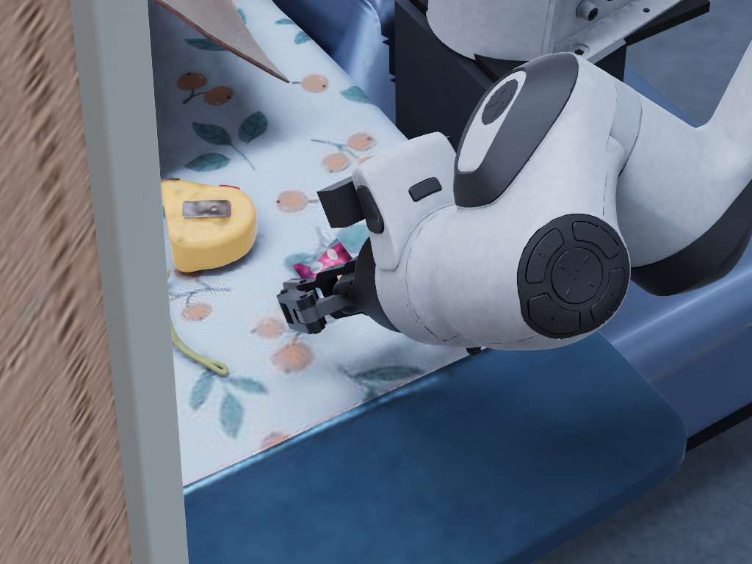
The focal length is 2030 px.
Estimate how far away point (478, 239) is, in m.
1.154
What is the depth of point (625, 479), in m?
1.345
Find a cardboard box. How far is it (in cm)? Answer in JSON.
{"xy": [236, 40], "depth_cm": 152.7}
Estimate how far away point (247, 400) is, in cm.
139.5
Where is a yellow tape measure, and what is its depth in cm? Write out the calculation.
Location: (222, 210)
Edge pixels: (167, 226), (256, 212)
Size in pixels = sqrt((256 - 167)**2 + (226 - 212)**2) = 90 px
Actual size ~ 6.6 cm
Depth = focal length * actual size / size in pixels = 2030 * 6.6 / 90 = 148.9 cm
